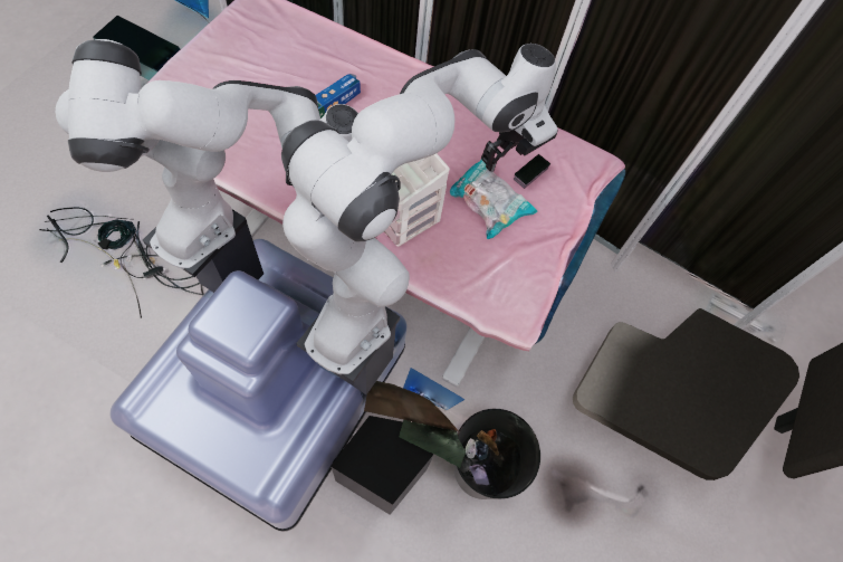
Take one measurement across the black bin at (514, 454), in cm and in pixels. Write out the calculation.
True span ~ 28.7 cm
Edge pixels: (497, 408), (497, 499)
Span in pixels = 499 - 408 = 91 px
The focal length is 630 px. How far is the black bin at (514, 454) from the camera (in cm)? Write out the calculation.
Distance from the camera = focal length * true span / span in pixels = 630 * 28.7 / 91 = 198.7 cm
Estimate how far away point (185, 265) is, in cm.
161.1
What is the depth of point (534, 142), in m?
1.296
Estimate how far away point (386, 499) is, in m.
1.845
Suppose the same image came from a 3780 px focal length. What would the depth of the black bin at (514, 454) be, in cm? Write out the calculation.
Distance from the camera = focal length * true span / span in pixels = 3780 * 28.7 / 91 = 1192.2 cm
